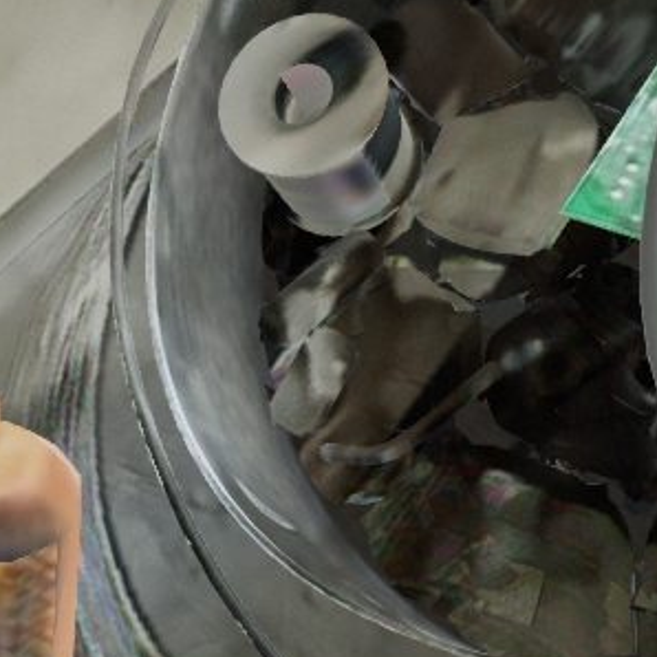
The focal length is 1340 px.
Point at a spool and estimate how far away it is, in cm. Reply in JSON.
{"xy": [303, 73], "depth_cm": 37.0}
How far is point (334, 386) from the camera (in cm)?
37.6
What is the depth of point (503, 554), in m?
0.359
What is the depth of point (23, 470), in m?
0.154
